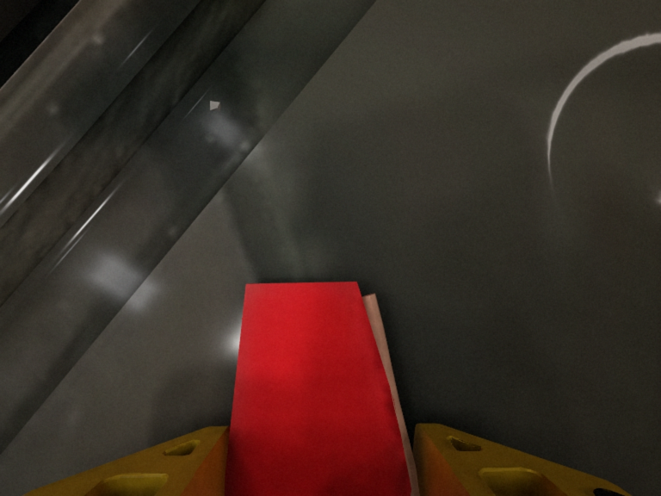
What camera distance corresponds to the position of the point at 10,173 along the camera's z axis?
0.274 feet

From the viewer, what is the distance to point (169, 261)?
0.300 ft

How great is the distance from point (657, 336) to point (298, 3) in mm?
134

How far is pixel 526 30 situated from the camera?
0.319ft

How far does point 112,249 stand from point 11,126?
36mm

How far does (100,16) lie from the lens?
8.6 centimetres

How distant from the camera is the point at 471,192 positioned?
0.09 metres

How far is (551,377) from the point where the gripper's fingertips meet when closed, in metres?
0.06

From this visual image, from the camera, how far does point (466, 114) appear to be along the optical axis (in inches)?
3.75

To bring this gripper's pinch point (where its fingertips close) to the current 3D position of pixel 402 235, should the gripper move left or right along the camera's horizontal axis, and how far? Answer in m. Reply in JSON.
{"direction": "right", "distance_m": 0.020}

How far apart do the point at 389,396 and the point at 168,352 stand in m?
0.06

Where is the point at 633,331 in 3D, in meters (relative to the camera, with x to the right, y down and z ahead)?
(0.077, 0.021, 0.092)

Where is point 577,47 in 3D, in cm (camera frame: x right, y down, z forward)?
(6.6, -5.4, 9.7)

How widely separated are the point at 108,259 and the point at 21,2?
0.09 m

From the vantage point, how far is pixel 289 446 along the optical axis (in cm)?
8.1

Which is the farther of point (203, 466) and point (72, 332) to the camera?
point (72, 332)

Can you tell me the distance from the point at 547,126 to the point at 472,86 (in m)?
0.02

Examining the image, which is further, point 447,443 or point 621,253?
point 621,253

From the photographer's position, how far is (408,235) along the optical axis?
93 millimetres

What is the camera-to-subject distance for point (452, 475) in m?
0.06

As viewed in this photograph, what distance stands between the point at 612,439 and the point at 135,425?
11.8cm

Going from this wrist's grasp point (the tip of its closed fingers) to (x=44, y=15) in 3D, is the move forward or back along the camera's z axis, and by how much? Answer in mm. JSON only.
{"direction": "forward", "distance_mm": 27}

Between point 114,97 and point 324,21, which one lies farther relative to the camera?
point 324,21

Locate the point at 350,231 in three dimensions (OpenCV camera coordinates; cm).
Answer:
(0.5, -0.4, 9.3)

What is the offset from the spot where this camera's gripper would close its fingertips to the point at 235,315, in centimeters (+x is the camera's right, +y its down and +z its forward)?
(-2.2, -3.0, 0.4)
